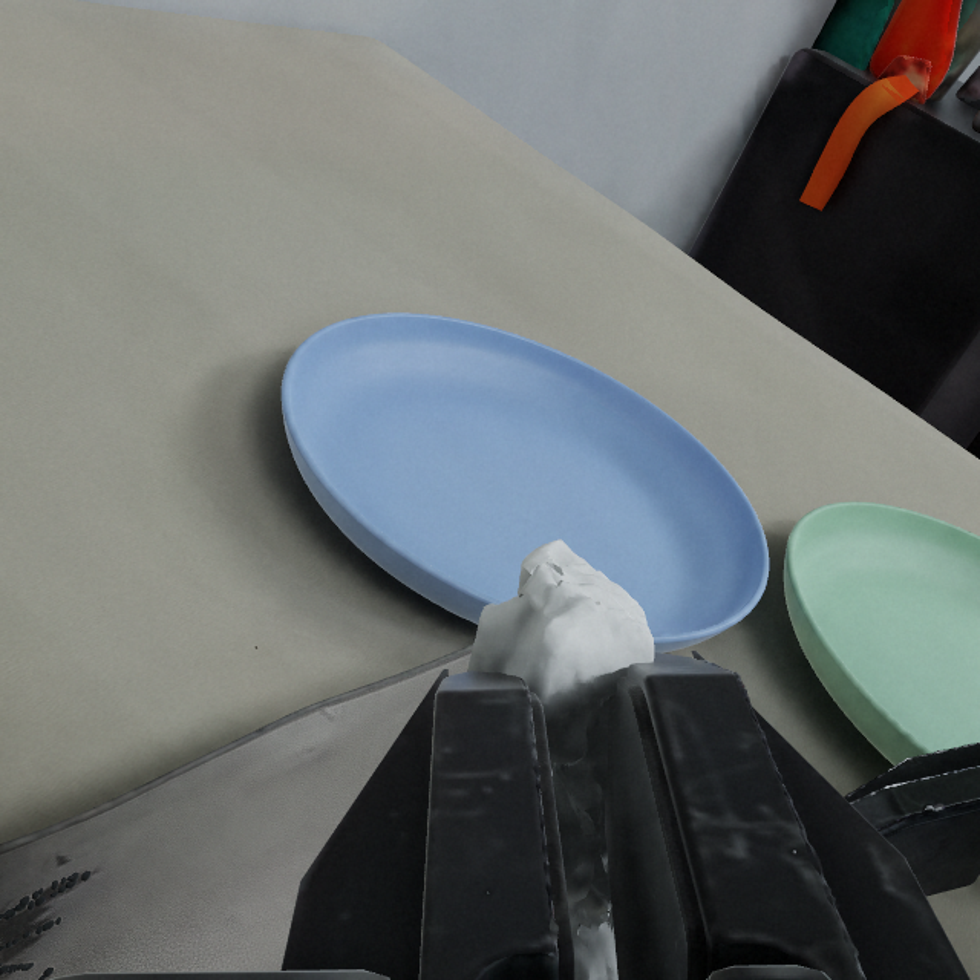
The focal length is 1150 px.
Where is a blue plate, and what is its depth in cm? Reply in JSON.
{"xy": [524, 455], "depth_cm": 46.3}
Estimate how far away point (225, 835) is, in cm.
23.8
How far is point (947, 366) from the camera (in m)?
1.328
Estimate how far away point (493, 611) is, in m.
0.093
